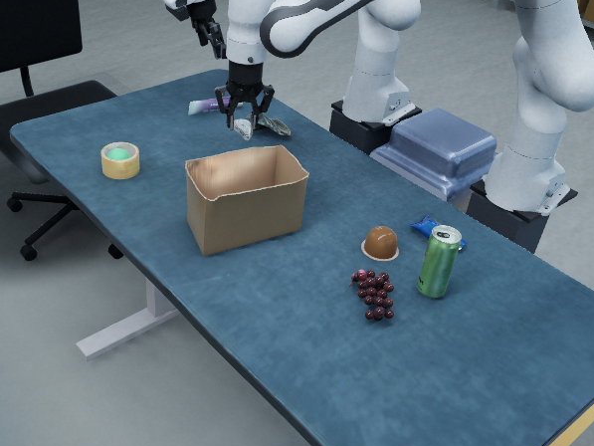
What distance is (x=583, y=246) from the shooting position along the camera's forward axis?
9.450 feet

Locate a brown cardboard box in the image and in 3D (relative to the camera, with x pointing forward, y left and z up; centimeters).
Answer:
[230, 203], at (137.7, 13.4, 3.9)

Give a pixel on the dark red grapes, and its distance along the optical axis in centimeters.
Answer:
[373, 288], 135.3 centimeters

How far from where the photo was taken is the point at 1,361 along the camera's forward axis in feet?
6.84

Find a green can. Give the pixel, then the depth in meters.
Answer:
(441, 254), 1.341 meters

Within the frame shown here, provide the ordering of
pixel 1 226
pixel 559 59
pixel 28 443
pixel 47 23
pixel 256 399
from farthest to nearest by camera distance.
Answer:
pixel 1 226, pixel 47 23, pixel 256 399, pixel 28 443, pixel 559 59

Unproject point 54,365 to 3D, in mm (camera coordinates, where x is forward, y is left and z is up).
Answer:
(2098, 754, -444)

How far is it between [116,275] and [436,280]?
55.74 inches

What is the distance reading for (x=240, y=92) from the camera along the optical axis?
151.7 cm

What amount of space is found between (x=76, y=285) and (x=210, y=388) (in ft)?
2.15

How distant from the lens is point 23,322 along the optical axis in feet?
7.30

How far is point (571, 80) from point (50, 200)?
1.92 metres

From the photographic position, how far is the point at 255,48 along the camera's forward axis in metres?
1.44

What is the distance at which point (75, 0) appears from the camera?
245.6 centimetres

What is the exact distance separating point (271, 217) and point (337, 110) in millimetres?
661

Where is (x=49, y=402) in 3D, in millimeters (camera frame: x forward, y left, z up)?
(1988, 729, -529)

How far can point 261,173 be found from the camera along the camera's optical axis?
1.55 m

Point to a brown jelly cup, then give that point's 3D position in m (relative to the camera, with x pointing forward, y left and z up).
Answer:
(375, 242), at (1.480, -0.164, -0.041)

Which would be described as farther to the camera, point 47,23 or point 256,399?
point 47,23

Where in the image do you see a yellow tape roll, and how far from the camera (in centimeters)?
(115, 166), 161.1 centimeters

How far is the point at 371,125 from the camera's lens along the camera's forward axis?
1.94 m

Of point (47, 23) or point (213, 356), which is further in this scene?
point (47, 23)
